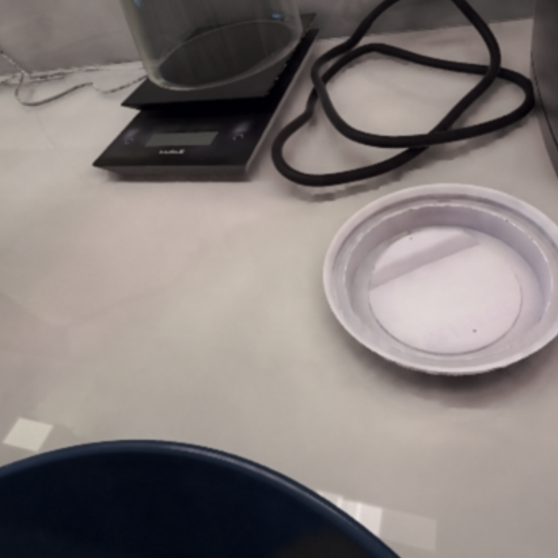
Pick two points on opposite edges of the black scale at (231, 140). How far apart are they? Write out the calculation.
Physical size ≈ 14.5 cm
Edge pixels: (96, 166), (294, 85)
Apparent size = √((294 - 96)² + (166 - 85)²) = 214 px
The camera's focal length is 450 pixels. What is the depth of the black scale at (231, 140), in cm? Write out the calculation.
Distance from the camera = focal length × physical size / apparent size = 450 × 14.5 / 214 = 30.5 cm
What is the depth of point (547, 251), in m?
0.177
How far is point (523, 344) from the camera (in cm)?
15.2
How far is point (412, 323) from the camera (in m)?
0.178
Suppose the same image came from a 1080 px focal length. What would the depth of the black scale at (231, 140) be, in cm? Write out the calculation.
Distance from the camera = focal length × physical size / apparent size = 1080 × 14.5 / 214 = 73.2 cm
